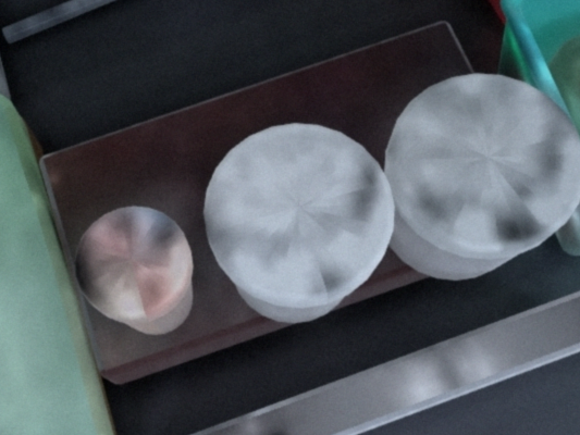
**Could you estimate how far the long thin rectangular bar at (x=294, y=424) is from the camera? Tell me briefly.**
0.219 meters.

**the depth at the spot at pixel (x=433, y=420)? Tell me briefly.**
0.269 meters, roughly.

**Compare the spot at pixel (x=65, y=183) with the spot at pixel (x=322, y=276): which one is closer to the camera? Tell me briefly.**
Should be the spot at pixel (x=322, y=276).

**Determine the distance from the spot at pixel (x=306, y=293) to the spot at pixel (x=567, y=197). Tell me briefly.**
approx 0.074 meters

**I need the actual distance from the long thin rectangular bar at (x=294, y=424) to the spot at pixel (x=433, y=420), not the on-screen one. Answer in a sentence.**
I get 0.069 meters.

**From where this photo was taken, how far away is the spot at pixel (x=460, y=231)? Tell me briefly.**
Roughly 0.210 meters.

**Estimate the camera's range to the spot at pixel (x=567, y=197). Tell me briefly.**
0.213 meters, roughly.

